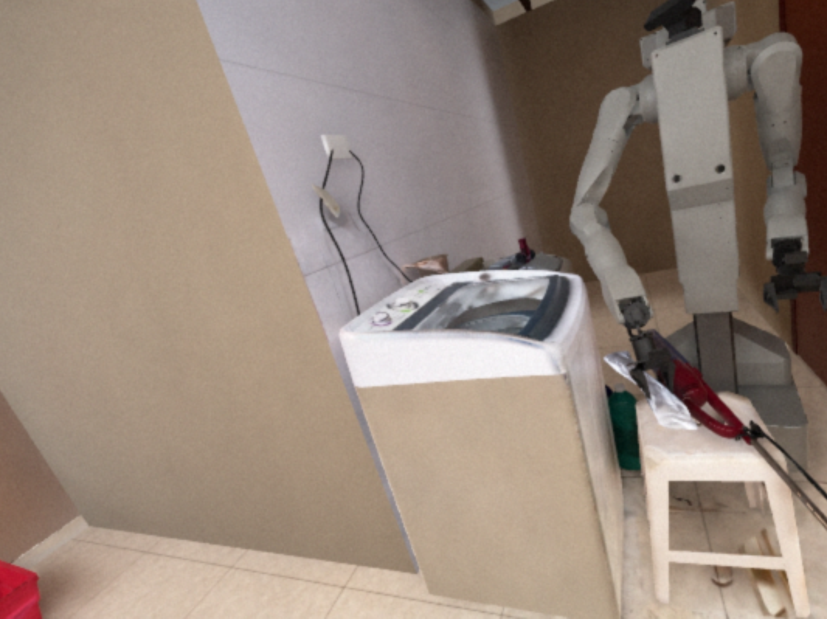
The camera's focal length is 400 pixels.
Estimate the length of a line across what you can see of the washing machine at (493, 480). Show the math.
True size ≈ 112.2 cm
Edge pixels: (456, 273), (516, 609)
Size in the image = √((516 - 456)² + (609 - 273)²) = 341 px
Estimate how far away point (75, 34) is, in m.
1.14
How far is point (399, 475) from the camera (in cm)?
119.7
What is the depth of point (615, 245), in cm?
122.0
